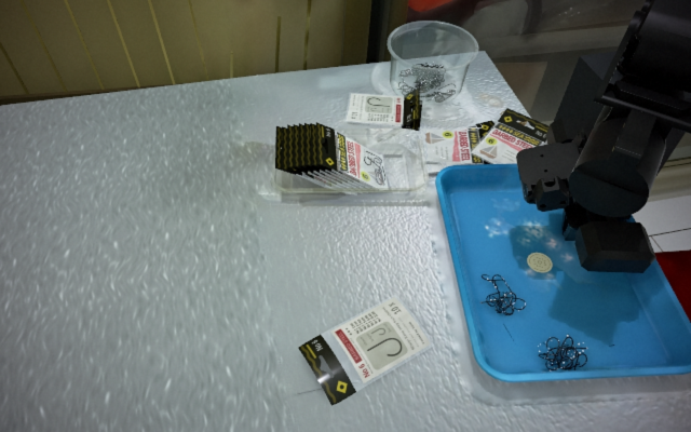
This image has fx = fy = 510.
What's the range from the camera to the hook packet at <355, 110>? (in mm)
Approx. 739 mm.
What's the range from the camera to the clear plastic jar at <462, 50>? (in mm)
Approx. 774 mm.
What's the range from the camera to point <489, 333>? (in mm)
Approx. 514 mm.
